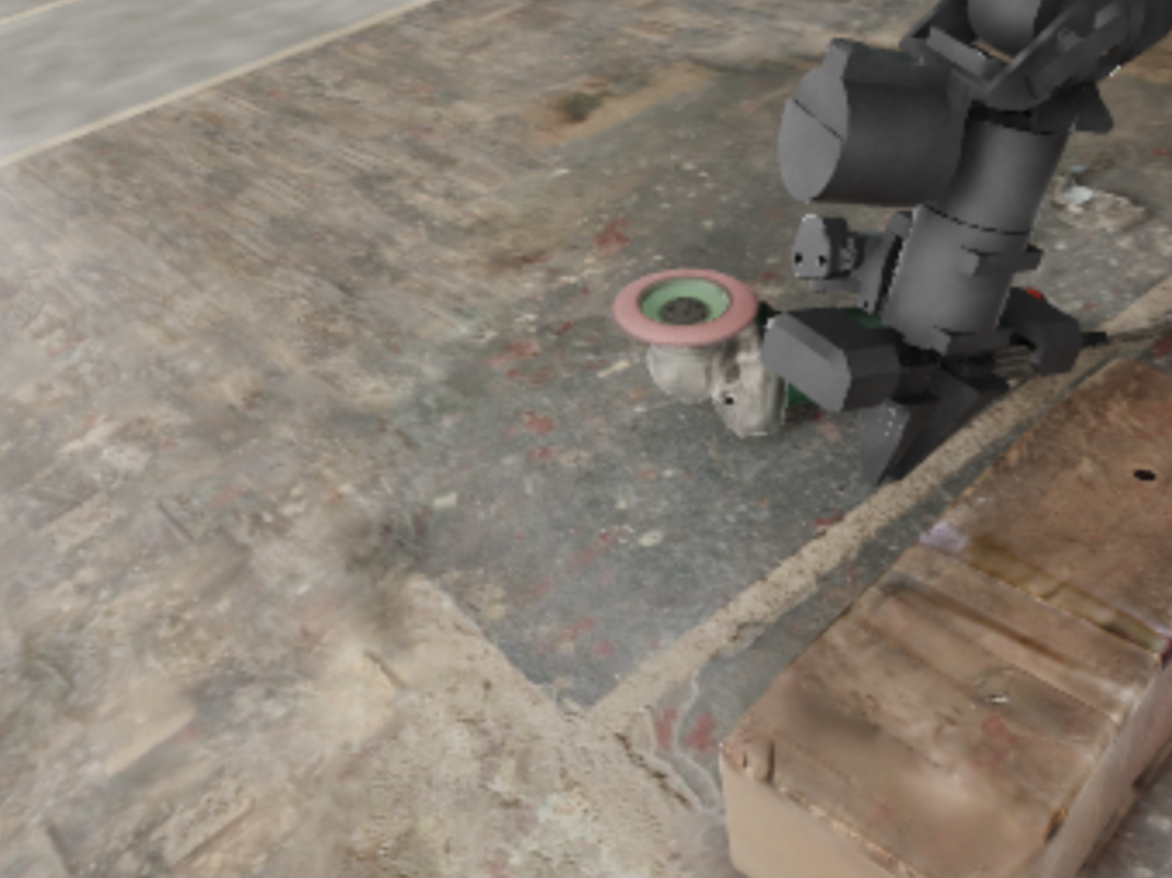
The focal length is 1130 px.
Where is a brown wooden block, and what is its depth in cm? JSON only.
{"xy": [900, 834], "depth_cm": 48.6}
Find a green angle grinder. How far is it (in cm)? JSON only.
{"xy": [668, 316], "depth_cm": 80.1}
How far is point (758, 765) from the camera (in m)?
0.52
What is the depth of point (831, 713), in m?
0.54
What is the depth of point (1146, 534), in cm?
60.0
